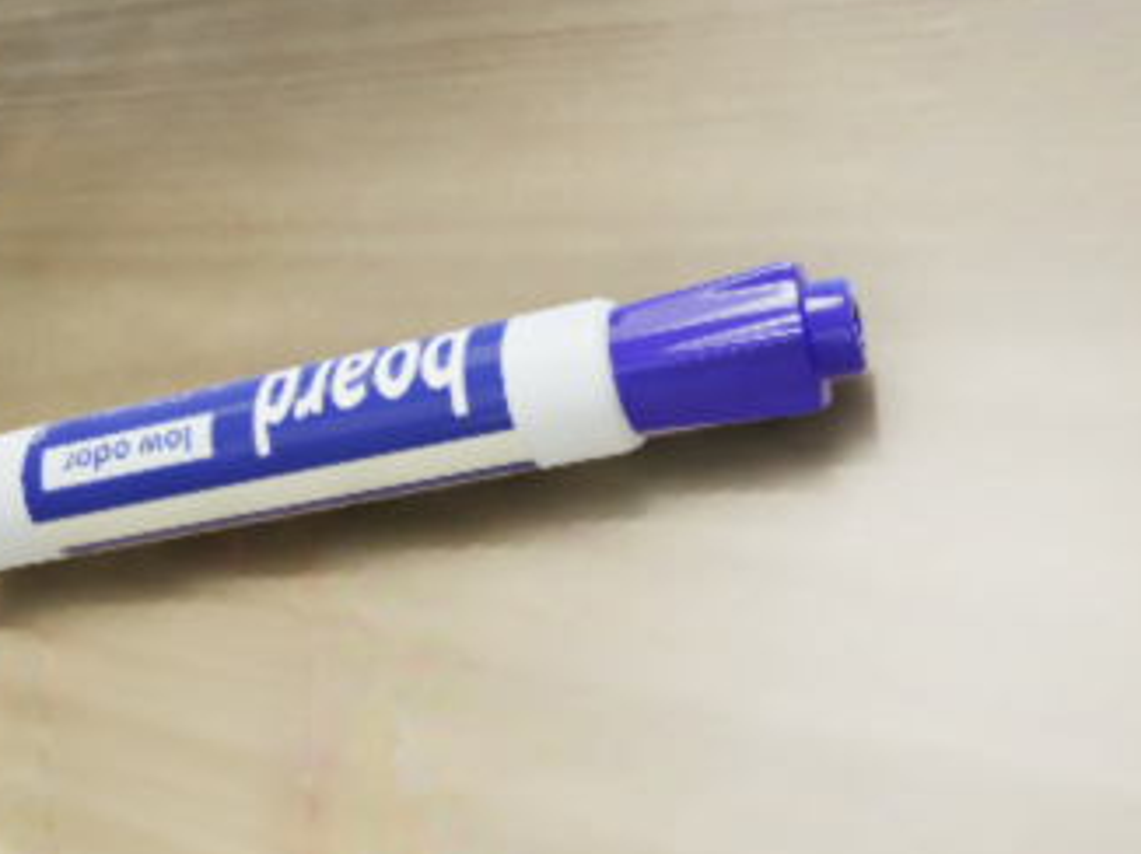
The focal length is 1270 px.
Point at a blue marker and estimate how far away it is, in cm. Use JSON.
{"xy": [442, 404], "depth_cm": 13.9}
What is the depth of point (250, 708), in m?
0.143
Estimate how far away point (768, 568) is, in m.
0.130
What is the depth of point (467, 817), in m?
0.125
